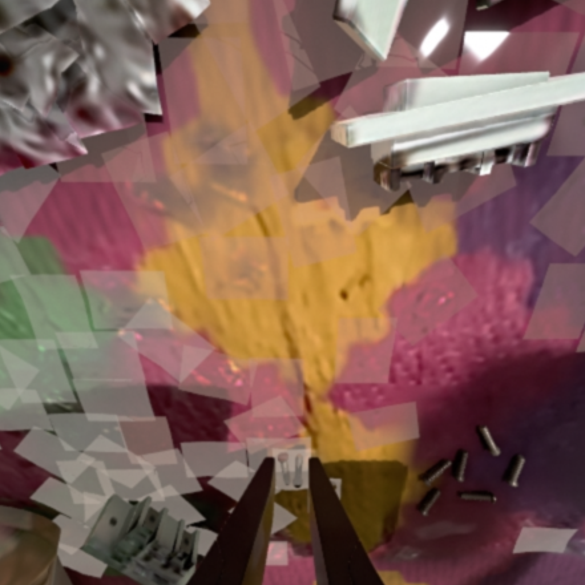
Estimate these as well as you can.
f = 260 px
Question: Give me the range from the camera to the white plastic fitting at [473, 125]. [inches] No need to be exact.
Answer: 2 inches

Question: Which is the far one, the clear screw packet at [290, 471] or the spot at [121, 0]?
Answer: The clear screw packet at [290, 471]

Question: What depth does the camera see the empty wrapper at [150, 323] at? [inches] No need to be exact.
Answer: 4 inches

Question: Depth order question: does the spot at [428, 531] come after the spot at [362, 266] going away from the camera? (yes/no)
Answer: Yes

